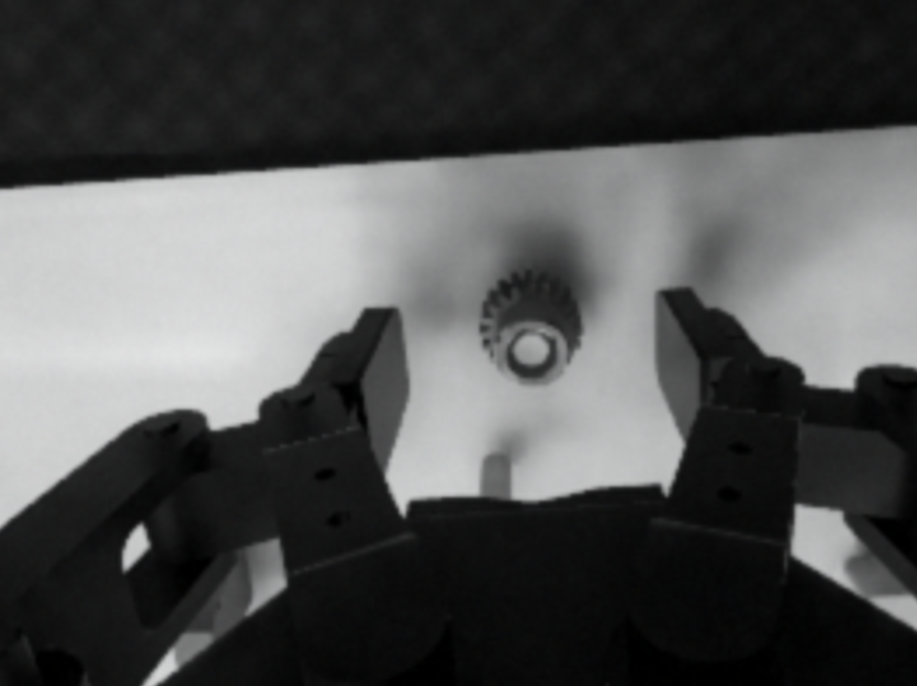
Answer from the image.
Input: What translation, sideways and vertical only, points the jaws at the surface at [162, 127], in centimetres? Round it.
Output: 8 left, then 4 up
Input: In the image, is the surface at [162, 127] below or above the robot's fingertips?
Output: above
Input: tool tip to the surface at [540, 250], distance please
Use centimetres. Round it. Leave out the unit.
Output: 2
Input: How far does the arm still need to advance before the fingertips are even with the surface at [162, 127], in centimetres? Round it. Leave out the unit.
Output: 2
